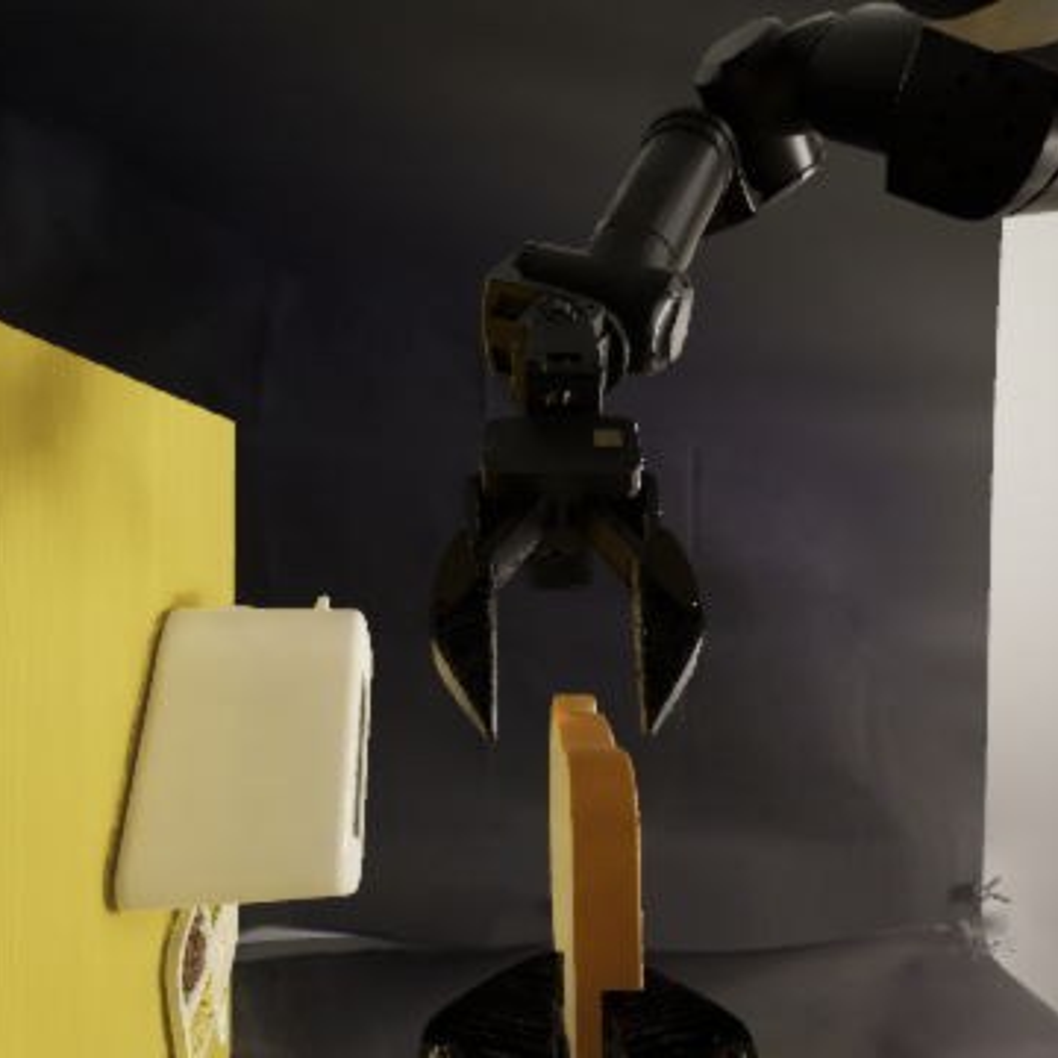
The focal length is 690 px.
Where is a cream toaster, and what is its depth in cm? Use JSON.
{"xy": [216, 806], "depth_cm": 50.0}
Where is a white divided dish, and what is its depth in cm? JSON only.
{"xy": [204, 962], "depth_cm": 64.1}
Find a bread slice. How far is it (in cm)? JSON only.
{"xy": [586, 797], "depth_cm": 15.5}
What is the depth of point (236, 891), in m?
0.49
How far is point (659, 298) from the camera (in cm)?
45.6
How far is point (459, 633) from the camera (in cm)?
28.0
